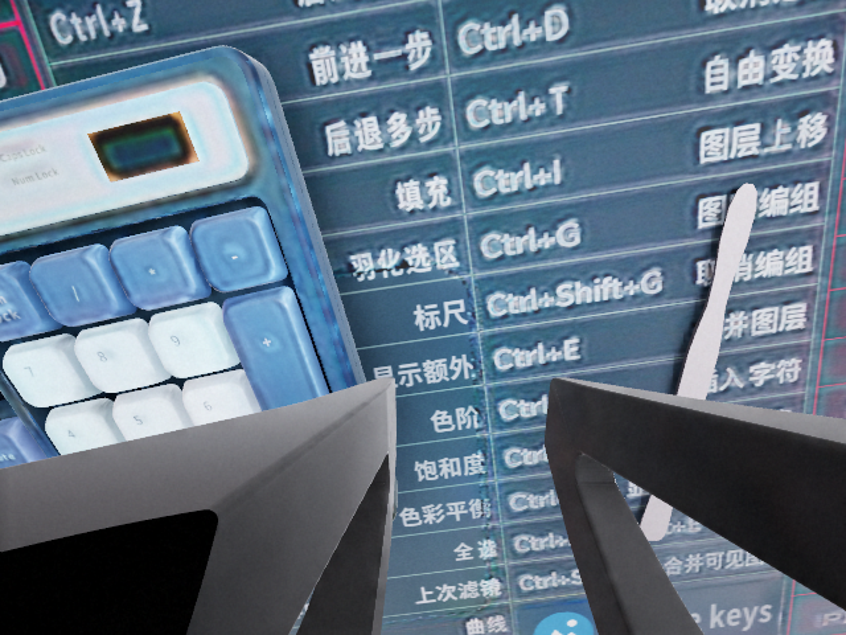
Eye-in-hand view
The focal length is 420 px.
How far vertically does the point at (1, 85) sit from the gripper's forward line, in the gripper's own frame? 0.064 m up
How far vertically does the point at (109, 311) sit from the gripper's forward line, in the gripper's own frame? 0.012 m up
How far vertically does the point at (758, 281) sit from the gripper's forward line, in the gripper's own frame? 0.012 m up
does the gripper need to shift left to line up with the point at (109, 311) Yes
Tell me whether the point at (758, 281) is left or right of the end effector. Right
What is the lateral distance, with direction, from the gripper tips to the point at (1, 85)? 0.119 m left
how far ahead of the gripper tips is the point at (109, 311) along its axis ~0.024 m
